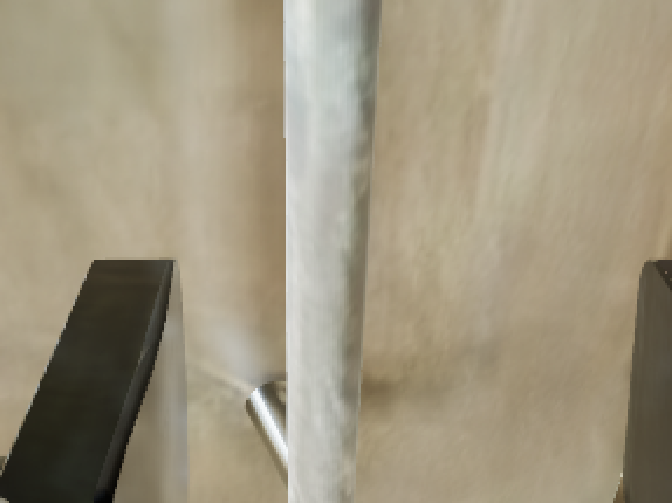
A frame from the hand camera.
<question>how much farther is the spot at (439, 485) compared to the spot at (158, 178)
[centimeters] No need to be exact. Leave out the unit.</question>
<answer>11</answer>
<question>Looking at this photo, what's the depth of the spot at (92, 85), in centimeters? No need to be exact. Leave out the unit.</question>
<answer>18</answer>
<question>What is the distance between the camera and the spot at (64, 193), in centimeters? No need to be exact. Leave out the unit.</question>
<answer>19</answer>
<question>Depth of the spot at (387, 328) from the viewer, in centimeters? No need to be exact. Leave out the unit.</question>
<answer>26</answer>
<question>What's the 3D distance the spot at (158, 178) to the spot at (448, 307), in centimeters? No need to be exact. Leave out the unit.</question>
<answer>8</answer>
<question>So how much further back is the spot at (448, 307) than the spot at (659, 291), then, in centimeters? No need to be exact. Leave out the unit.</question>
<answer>16</answer>
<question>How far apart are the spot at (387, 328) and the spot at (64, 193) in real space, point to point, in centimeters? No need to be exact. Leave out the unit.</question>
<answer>8</answer>
